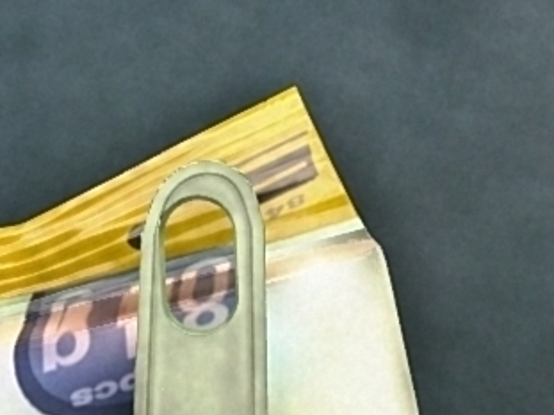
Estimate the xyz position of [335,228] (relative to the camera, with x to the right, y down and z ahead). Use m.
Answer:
(0.013, 0.004, 0.229)

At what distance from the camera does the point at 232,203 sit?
0.18 meters

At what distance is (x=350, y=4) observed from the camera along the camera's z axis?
24.6cm

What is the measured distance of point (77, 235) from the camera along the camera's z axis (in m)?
0.22

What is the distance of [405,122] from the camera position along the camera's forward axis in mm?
245

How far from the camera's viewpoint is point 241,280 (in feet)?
0.60

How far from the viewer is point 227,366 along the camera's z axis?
184mm

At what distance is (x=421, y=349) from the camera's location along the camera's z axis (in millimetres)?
241

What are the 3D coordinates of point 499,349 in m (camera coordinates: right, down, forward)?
(0.050, 0.032, 0.241)

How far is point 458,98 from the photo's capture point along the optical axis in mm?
245

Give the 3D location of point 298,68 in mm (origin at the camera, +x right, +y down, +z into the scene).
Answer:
(5, -32, 245)

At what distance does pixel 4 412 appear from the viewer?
0.687 ft

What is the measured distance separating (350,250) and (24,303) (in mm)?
71
